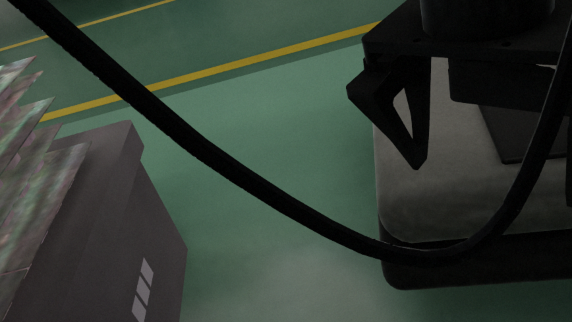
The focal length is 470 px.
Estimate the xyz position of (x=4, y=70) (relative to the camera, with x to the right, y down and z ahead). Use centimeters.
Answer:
(-32.8, -10.5, 54.8)

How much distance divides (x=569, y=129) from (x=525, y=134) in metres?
0.36

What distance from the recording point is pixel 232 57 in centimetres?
153.4

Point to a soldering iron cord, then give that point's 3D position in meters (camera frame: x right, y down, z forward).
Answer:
(162, 116), at (-0.024, -0.009, 0.092)

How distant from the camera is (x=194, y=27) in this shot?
1.92 metres

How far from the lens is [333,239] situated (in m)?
0.11

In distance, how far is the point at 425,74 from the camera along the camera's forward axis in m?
0.29

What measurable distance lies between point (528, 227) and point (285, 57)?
3.386 feet

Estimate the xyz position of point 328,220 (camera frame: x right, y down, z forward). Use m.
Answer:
(0.010, 0.014, 0.111)

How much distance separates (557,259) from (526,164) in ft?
1.56

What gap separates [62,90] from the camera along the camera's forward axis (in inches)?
67.47

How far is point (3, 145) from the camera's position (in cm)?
51.3

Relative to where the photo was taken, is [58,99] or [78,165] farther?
[58,99]

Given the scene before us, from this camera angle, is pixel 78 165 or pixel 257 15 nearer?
pixel 78 165

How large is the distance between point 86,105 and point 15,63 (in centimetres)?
101.5

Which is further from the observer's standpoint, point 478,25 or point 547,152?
point 478,25

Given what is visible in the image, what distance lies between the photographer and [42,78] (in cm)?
188.9

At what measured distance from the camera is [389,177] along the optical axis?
1.765ft
